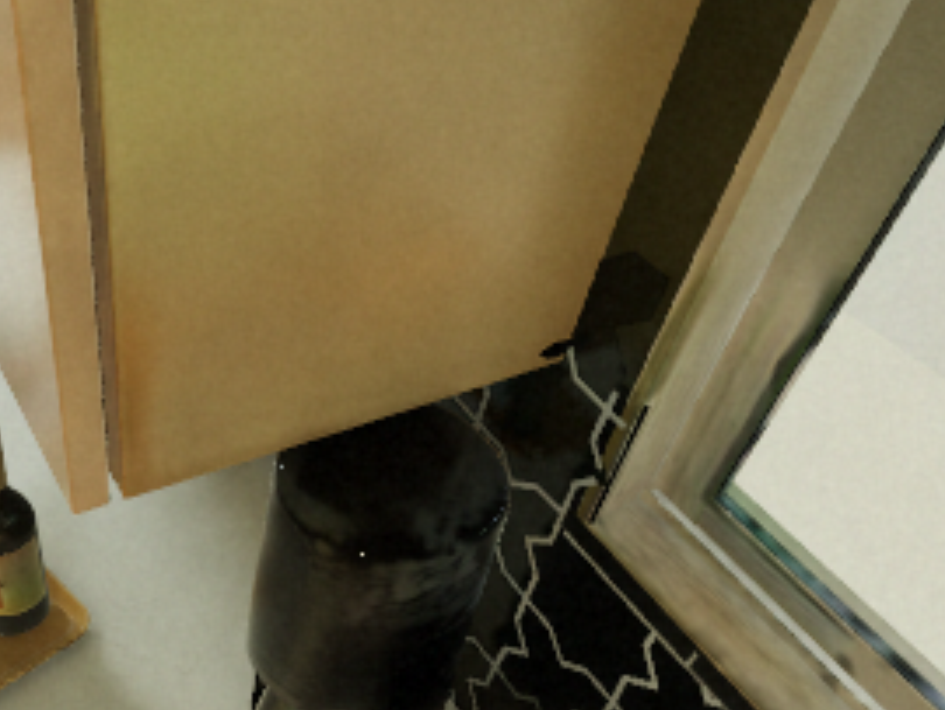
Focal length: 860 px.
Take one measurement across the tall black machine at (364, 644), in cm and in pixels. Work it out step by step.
True size ~ 14.1 cm
Edges: (245, 623), (458, 662)
Apparent size = sqrt((458 - 245)**2 + (662 - 623)**2) = 217 px
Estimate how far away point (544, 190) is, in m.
0.46
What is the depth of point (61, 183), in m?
0.30
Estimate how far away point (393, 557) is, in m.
0.45
